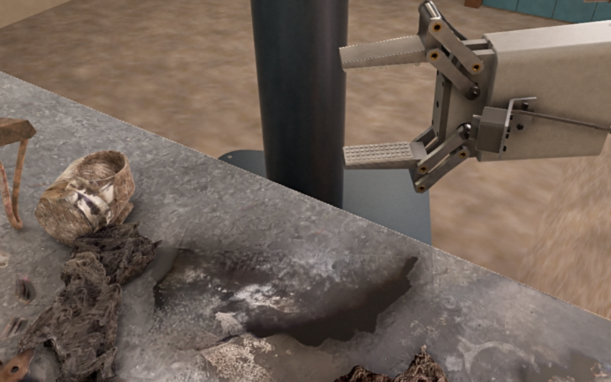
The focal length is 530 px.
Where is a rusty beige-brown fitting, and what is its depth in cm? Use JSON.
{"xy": [88, 205], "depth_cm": 68.3}
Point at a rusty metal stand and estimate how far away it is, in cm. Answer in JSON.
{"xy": [9, 129], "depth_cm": 66.0}
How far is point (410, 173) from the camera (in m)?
0.45
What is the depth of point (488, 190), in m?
1.61
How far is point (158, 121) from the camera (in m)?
1.95
